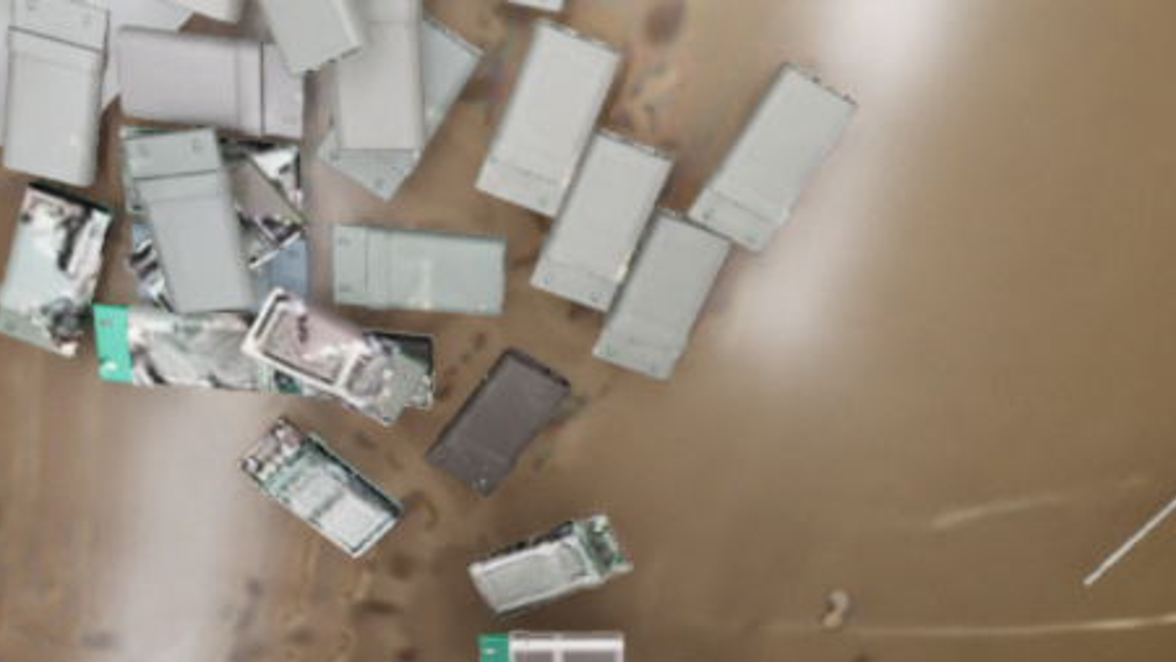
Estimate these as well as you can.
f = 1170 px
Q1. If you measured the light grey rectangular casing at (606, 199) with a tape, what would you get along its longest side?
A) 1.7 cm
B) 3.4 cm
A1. A

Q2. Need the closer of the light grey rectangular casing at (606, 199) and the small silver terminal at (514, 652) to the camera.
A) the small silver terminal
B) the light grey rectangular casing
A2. B

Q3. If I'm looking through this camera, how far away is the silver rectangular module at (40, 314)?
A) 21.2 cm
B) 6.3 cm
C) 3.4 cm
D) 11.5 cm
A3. D

